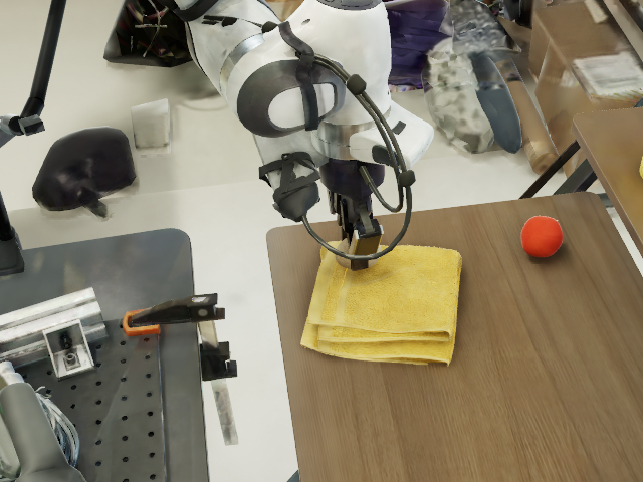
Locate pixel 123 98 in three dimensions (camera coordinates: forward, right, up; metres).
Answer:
(2.810, -0.556, 0.399)

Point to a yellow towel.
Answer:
[401, 325]

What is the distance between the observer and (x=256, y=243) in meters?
2.340

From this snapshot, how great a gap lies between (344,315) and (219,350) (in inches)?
5.92

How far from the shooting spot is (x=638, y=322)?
3.798 feet

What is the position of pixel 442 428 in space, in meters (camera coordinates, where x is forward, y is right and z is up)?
(1.056, 0.128, -0.199)

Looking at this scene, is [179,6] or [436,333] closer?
[179,6]

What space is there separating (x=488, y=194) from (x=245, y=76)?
1.568 metres

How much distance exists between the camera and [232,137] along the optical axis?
265.8cm

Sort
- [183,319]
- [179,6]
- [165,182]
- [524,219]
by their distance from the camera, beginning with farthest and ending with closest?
[165,182] → [524,219] → [183,319] → [179,6]

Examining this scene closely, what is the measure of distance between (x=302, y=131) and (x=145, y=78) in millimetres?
1878

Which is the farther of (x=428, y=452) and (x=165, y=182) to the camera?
(x=165, y=182)

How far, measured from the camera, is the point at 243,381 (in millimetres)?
2032

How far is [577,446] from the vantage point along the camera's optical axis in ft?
3.383

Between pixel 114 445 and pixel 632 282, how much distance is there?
0.644 meters

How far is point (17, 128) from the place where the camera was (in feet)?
3.357

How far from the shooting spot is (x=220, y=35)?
3.286 feet

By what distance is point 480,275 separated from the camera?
1.227 meters
